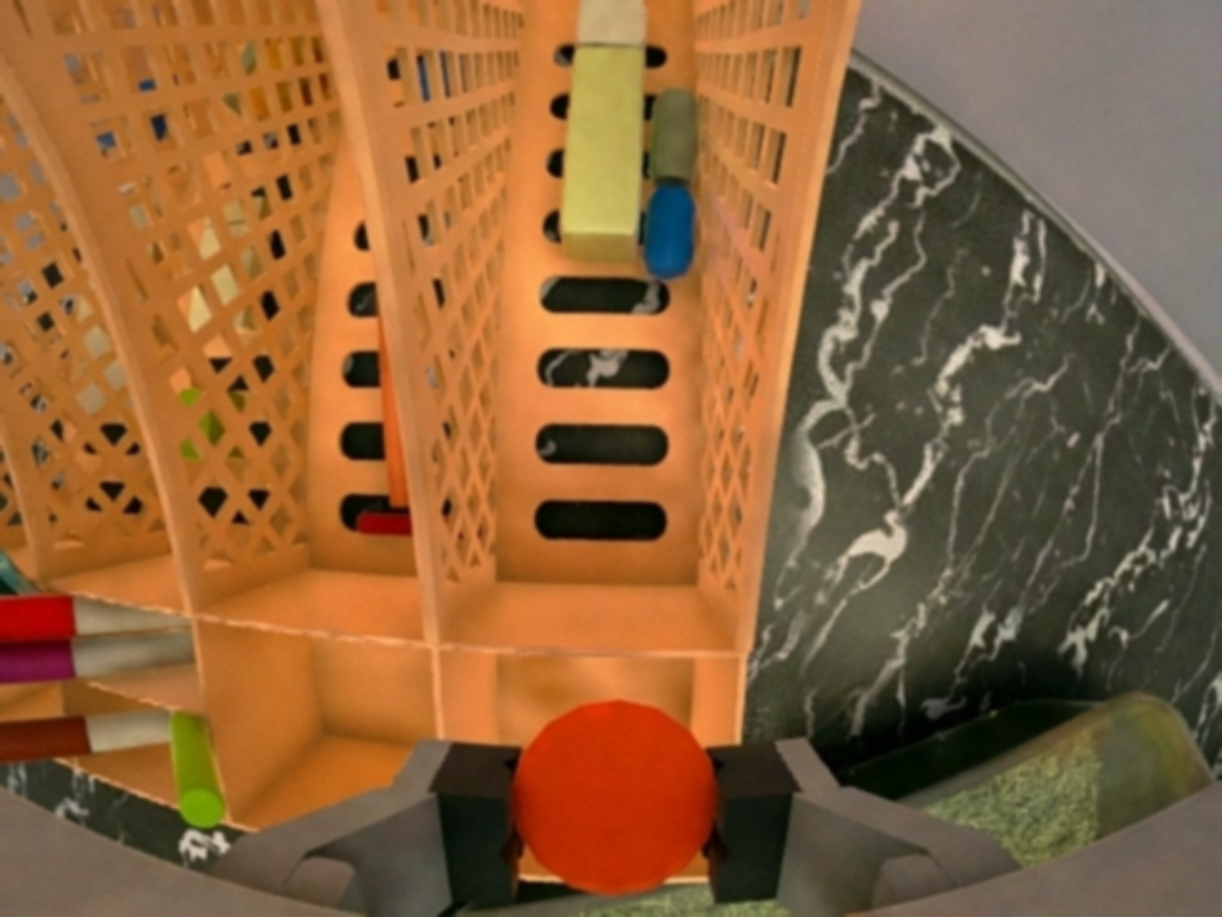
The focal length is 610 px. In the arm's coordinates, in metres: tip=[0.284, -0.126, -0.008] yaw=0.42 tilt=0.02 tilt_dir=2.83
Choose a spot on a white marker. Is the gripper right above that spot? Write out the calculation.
White marker: pixel (107, 738)
Where the gripper would land: (612, 750)
Gap right in the image ≈ -0.174 m
Gap up in the image ≈ -0.049 m
Image right, in the arm's axes = (cos(yaw), sin(yaw)) = (cos(0.42), sin(0.42)) = (0.913, 0.408)
Image up, in the arm's axes = (-sin(yaw), cos(yaw)) = (-0.408, 0.913)
Move = gap right · image right + gap up · image up = -0.174 · (0.913, 0.408) + (-0.049) · (-0.408, 0.913) = (-0.139, -0.116) m
Goal = tip + move = (0.284, -0.126) + (-0.139, -0.116) = (0.145, -0.242) m
Distance to move = √((-0.139)² + (-0.116)²) = 0.181 m
Lined up (within 0.02 m)? 0.181 ≥ 0.02, so no
